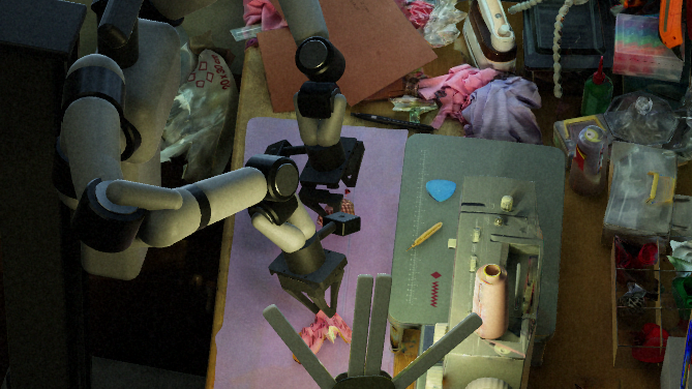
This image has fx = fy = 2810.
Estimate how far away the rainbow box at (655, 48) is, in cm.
455.1
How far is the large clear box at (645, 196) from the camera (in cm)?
447.0
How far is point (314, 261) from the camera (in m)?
4.03
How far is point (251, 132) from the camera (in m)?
4.60
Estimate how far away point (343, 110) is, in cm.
430.4
